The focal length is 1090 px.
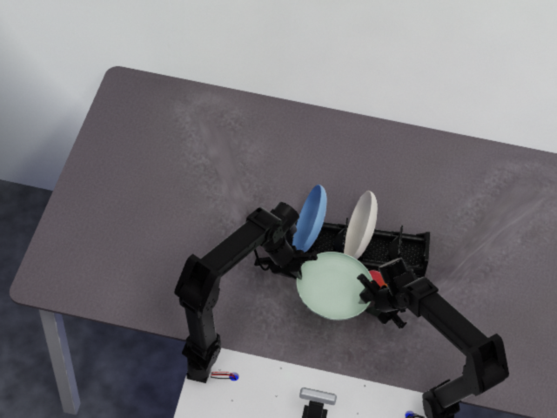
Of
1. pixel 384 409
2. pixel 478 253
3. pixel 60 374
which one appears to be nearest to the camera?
pixel 384 409

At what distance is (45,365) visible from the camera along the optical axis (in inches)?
142.99

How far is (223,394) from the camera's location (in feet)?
9.06

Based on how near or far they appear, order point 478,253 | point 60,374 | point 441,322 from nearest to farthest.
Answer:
point 441,322, point 478,253, point 60,374

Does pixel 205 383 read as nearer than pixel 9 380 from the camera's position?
Yes

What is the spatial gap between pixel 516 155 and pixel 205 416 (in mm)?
1258

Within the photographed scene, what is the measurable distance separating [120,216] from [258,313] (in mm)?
498

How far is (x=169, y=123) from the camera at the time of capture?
129.57 inches

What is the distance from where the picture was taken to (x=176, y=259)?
3.00 meters

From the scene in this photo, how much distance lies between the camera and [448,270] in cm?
302.1

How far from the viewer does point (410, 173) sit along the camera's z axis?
3.22 m

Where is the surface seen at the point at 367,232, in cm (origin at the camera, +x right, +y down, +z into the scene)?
(23.4, 6.0, 285.9)

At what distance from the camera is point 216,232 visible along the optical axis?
306.0 cm

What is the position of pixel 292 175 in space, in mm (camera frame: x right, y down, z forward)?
(42, -98, 3195)

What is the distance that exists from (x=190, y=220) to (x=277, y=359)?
50.0 cm

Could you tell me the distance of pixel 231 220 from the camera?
10.124 ft

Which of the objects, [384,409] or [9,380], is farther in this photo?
[9,380]

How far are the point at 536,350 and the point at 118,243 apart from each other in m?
1.17

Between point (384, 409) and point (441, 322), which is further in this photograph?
point (384, 409)

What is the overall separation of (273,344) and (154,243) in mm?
454

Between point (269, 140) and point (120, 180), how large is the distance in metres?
0.46

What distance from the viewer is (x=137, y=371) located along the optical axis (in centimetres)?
363.5

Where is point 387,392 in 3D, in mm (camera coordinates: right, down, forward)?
(279, 468, 2788)
